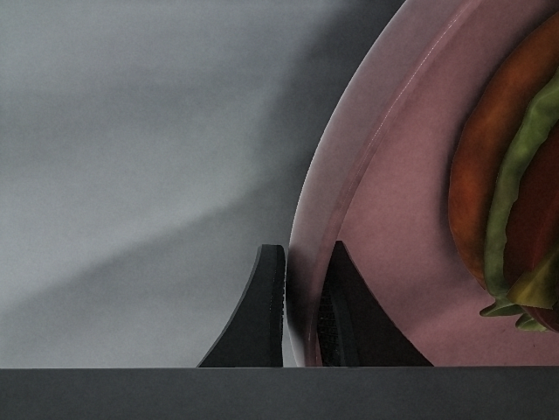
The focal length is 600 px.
depth of the spot at (523, 241)
In meters, please. Round it.
Answer:
0.15 meters
How far is the spot at (482, 253) from me, looking through this camera, in meters? Round it.
Answer:
0.17 meters
Please tell me the depth of the spot at (193, 292) as seen from the camera. In meters, please. Round it.
Answer:
0.20 meters
How far into the scene is the spot at (252, 321), counting from the camera, in meters? Round it.
Answer:
0.12 meters
I want to know how far the spot at (417, 107) is from the camera. In meters, please. Round it.
Answer:
0.16 meters
